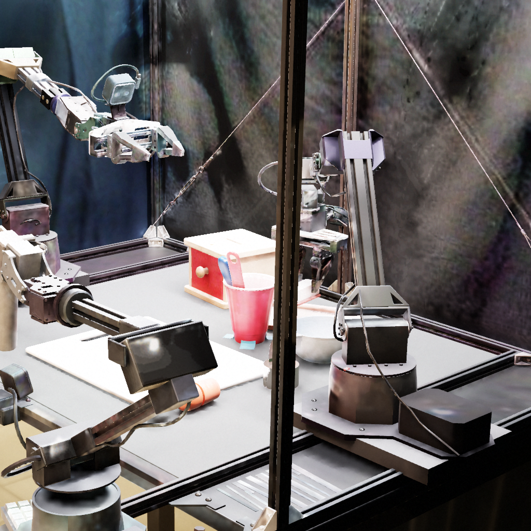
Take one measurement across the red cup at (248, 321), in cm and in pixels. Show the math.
Real size ≈ 14.5 cm
Edge pixels: (248, 272), (248, 349)
Apparent size = 349 - 272 = 77 px
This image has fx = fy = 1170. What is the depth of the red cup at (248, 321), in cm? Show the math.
Distance from the camera = focal length × real size / apparent size = 1170 × 14.5 / 77 = 220.3 cm
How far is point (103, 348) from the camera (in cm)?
203.9
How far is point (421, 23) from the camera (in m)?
2.089
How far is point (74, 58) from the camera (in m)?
2.512
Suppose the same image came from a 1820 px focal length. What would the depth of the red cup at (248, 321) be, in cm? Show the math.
Distance from the camera = focal length × real size / apparent size = 1820 × 14.5 / 77 = 342.7 cm
